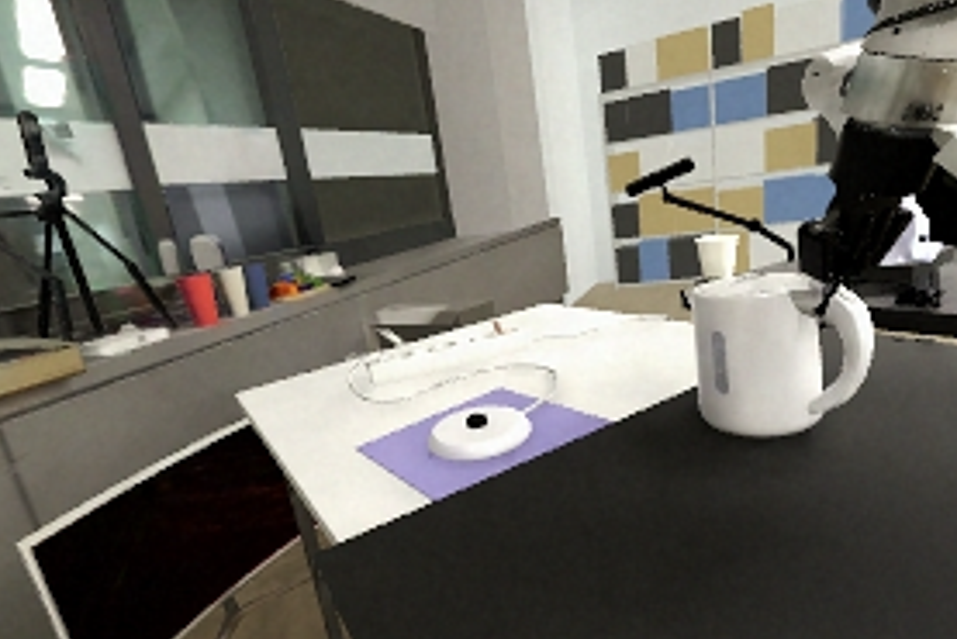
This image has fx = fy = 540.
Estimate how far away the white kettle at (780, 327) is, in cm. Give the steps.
True size ~ 16.9 cm
Edges: (773, 272), (794, 431)
Size in the image = sqrt((794 - 773)**2 + (431 - 272)**2) = 160 px
Depth = focal length * true size / size in the image = 540 * 16.9 / 160 = 57.0 cm
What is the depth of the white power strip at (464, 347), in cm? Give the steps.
True size ~ 32.0 cm
Edges: (369, 371), (531, 331)
Size in the image = sqrt((531 - 369)**2 + (371 - 331)**2) = 167 px
Depth = focal length * true size / size in the image = 540 * 32.0 / 167 = 103.5 cm
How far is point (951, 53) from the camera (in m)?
0.38
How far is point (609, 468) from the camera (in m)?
0.58
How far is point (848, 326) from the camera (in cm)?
51.8
